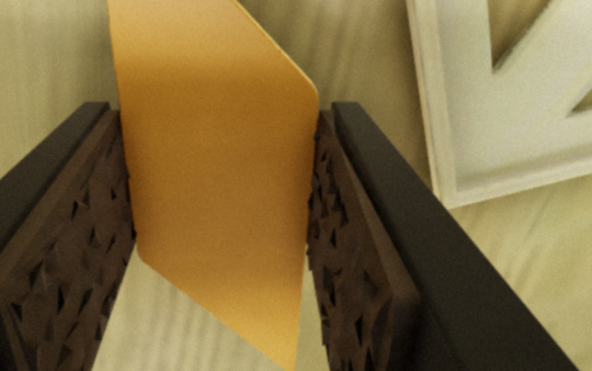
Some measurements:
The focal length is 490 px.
Question: Report the depth difference of the spot at (448, 142) with respect to the spot at (183, 262).
A) 44 mm
B) 31 mm
Answer: B

Question: For this image, is the spot at (243, 205) less than 30 mm away from the camera?
A) No
B) Yes
Answer: A

Question: If you stretched a string from the orange parallelogram at pixel (258, 124) straight to the spot at (448, 142), how long would it be?
A) 14 mm
B) 7 mm
C) 56 mm
D) 28 mm
Answer: C

Question: Tell me how far into the scene the orange parallelogram at pixel (258, 124) sits, measured from the camera.
A) 74 mm
B) 111 mm
Answer: A

